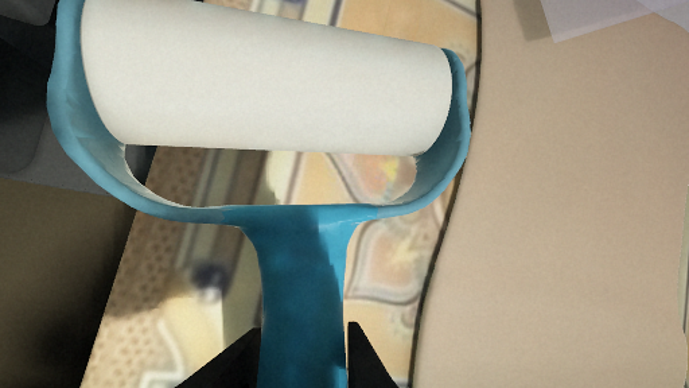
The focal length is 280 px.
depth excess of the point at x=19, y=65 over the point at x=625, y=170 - 8.5in
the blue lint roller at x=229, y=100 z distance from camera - 2.8in
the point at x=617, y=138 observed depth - 9.3in
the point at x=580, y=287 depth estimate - 8.4in
